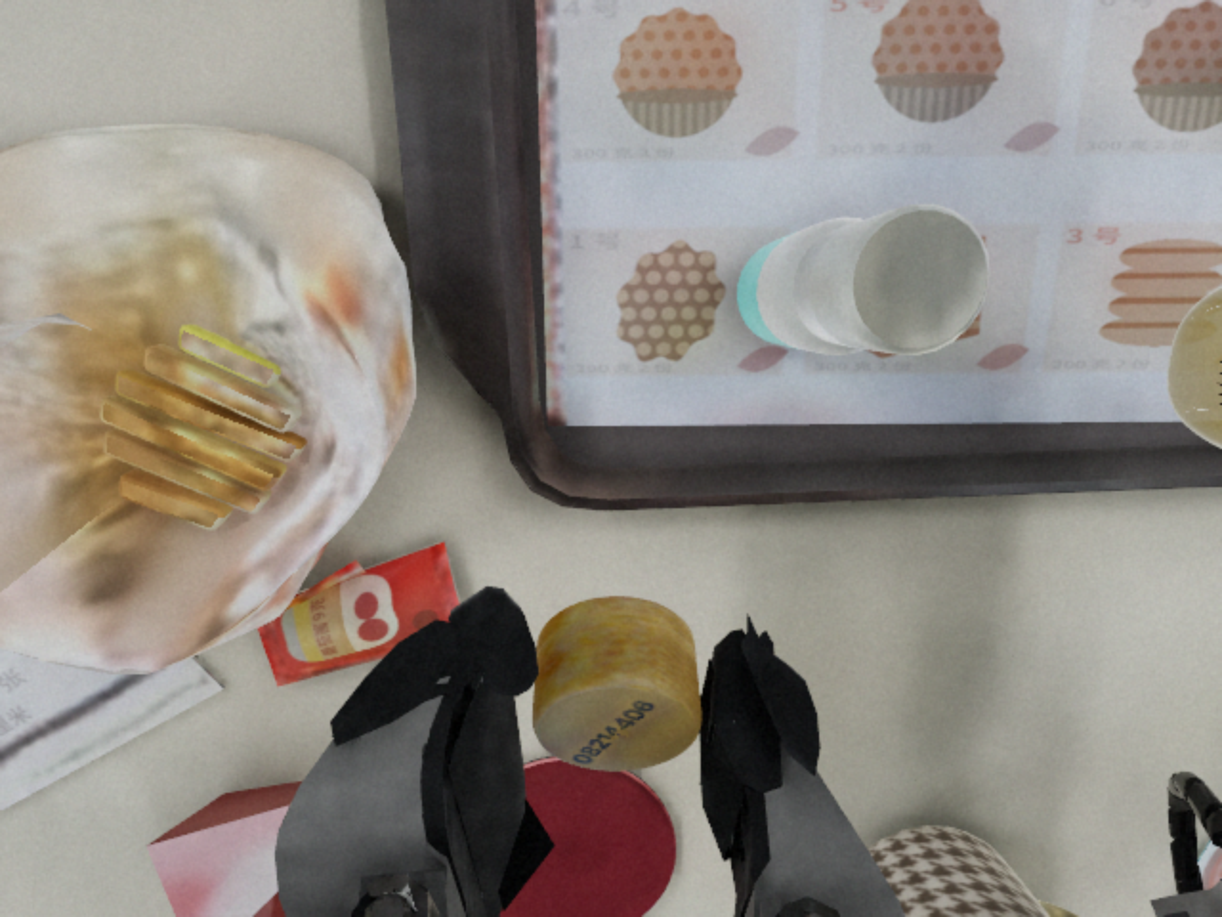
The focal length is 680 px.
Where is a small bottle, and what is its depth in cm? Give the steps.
Location: (789, 314)
Edges: (798, 231), (800, 349)
Size in pixels = √((800 − 798)² + (349 − 231)²) = 118 px
Physical size ≈ 3.2 cm
Distance from the camera = focal length × physical size / size in pixels = 680 × 3.2 / 118 = 18.4 cm
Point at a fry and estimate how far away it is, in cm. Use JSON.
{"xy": [237, 455], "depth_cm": 22.6}
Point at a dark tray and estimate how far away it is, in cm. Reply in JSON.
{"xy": [474, 69], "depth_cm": 21.3}
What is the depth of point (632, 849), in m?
0.293
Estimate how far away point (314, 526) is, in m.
0.229
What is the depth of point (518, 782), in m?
0.116
